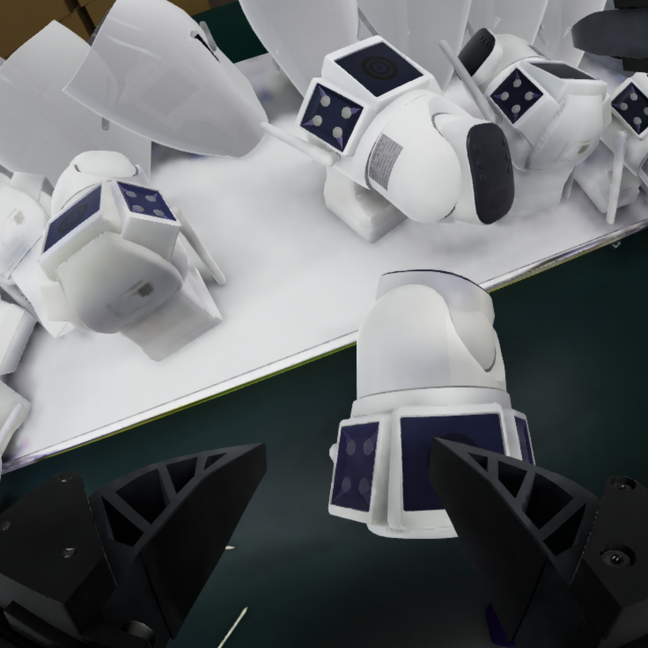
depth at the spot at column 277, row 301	33.8 centimeters
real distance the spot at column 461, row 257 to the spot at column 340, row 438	22.4 centimeters
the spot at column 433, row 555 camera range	26.8 centimeters
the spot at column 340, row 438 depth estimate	19.5 centimeters
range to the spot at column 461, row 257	33.5 centimeters
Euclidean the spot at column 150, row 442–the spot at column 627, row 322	51.7 centimeters
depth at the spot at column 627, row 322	31.5 centimeters
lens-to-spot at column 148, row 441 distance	32.9 centimeters
